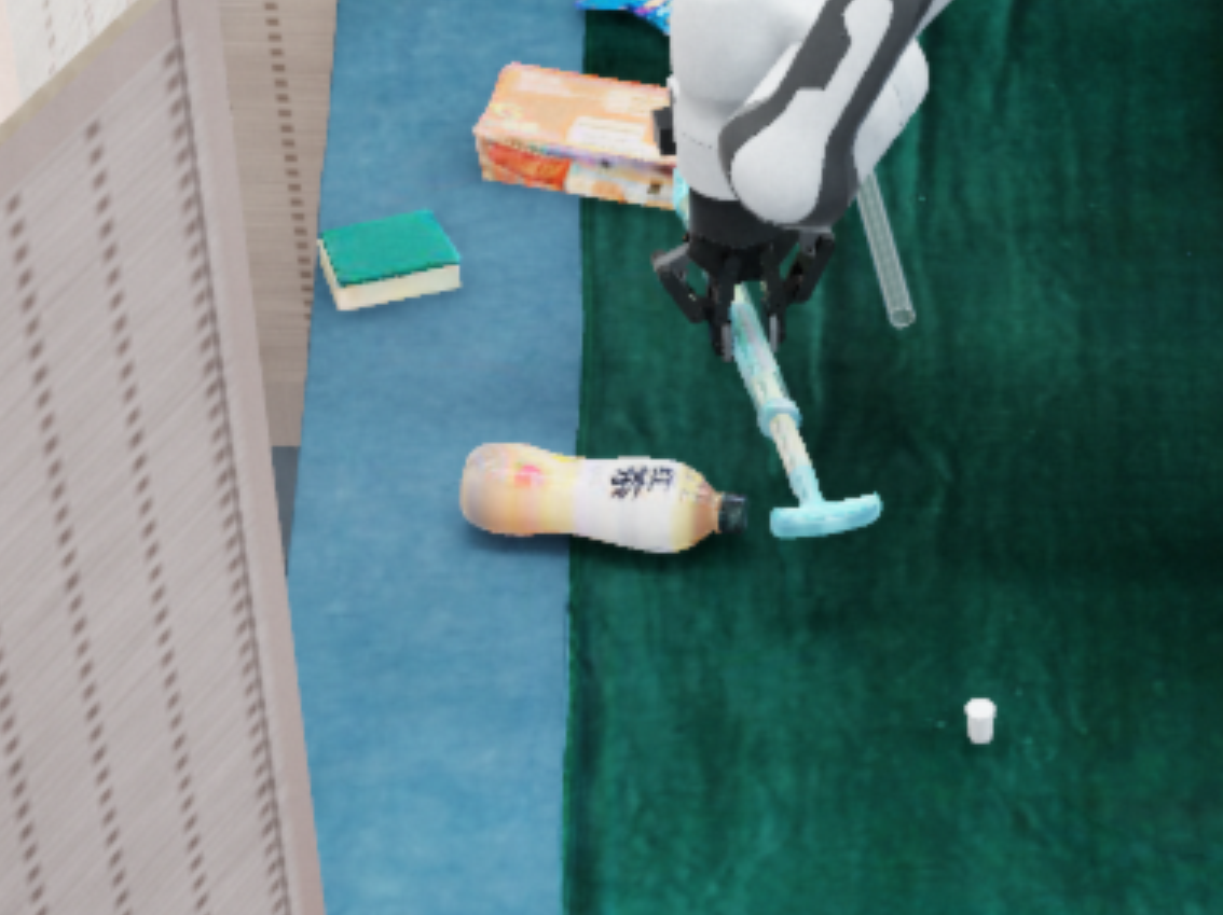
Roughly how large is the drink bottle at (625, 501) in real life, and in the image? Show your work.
Actual size ≈ 18.4 cm
Edge pixels: (463, 484), (718, 512)
Apparent size = √((718 − 463)² + (512 − 484)²) = 257 px
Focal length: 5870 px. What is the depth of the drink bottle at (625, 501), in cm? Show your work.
Depth = focal length × actual size ÷ apparent size = 5870 × 18.4 ÷ 257 = 420.3 cm
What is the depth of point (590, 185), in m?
4.508
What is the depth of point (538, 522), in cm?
420.4
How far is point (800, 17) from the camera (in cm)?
400.5
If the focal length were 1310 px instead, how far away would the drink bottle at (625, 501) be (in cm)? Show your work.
Depth = focal length × actual size ÷ apparent size = 1310 × 18.4 ÷ 257 = 93.8 cm
